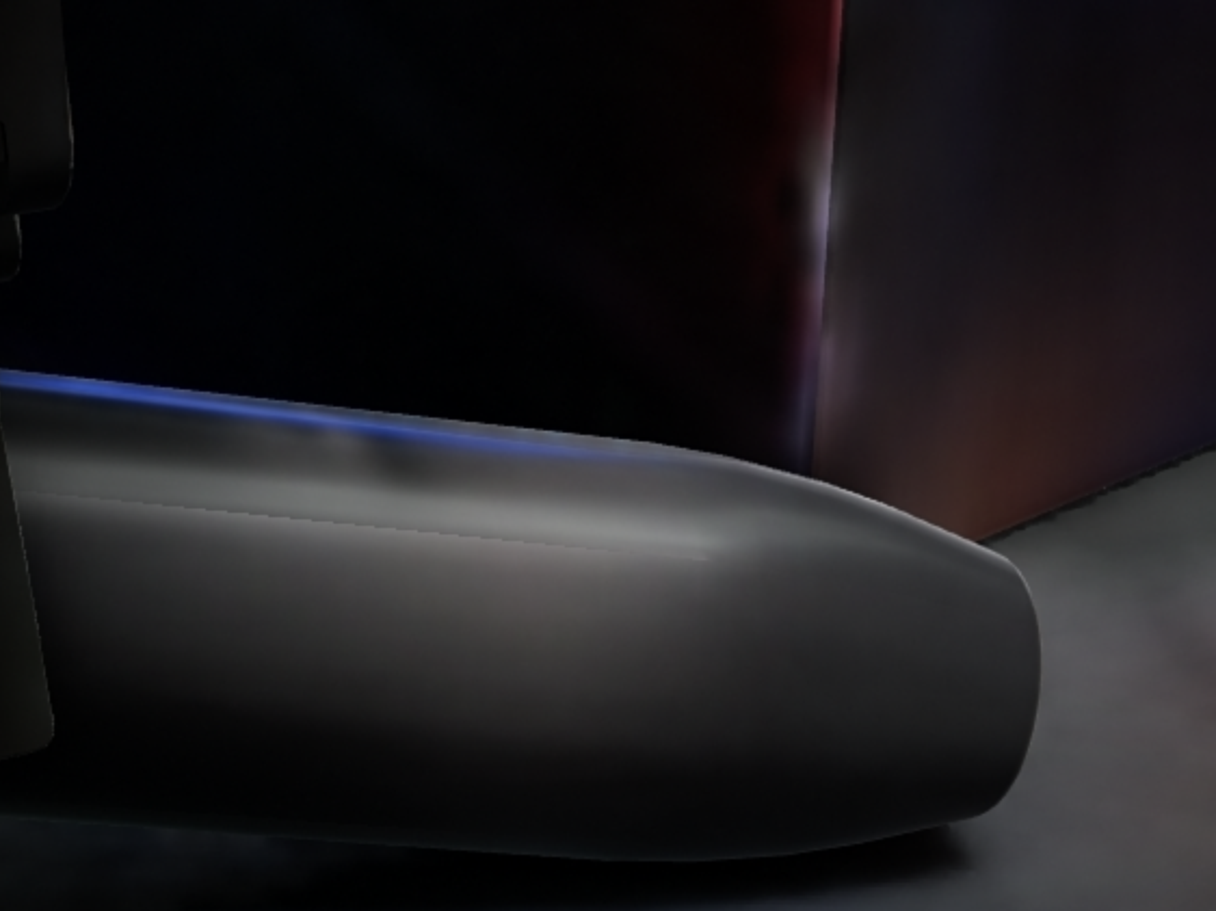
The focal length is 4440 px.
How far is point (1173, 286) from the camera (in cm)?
53.5
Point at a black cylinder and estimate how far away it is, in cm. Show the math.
Pixel: (215, 609)
Edges: (495, 852), (526, 428)
Apparent size = √((526 - 495)² + (852 - 428)²) = 425 px
Actual size ≈ 3.8 cm
Distance from the camera = focal length · actual size / apparent size = 4440 · 3.8 / 425 = 39.7 cm
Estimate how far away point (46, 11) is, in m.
0.335
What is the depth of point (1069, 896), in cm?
41.5
